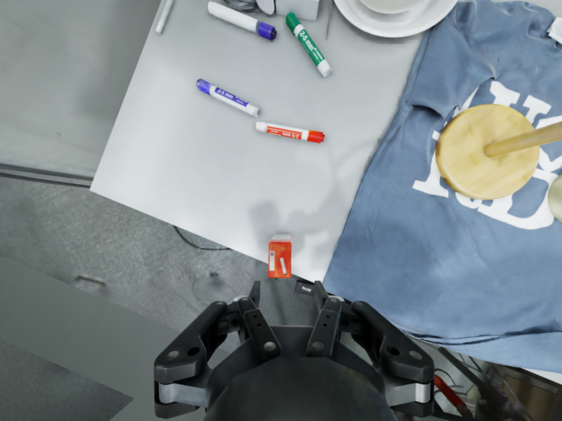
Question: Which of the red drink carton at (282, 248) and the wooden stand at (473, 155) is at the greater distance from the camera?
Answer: the wooden stand

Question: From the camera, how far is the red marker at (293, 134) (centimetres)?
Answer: 31.1 centimeters

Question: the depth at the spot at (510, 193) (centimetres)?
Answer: 30.2 centimeters

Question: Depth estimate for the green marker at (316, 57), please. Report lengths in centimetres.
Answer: 30.9 centimeters

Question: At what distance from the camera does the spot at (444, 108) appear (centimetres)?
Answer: 28.4 centimeters

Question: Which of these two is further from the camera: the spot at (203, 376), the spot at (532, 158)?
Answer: the spot at (532, 158)

